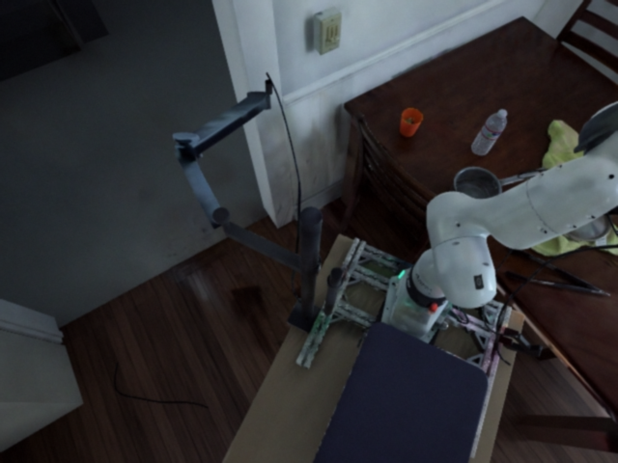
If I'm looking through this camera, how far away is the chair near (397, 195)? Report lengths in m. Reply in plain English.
The camera sees the chair near (397, 195) at a depth of 1.37 meters.
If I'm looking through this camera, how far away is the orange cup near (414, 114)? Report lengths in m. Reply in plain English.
The camera sees the orange cup near (414, 114) at a depth of 1.38 meters.
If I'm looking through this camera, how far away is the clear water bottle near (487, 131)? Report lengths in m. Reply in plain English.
The camera sees the clear water bottle near (487, 131) at a depth of 1.27 meters.
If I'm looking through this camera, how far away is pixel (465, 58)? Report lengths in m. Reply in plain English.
The camera sees pixel (465, 58) at a depth of 1.59 meters.
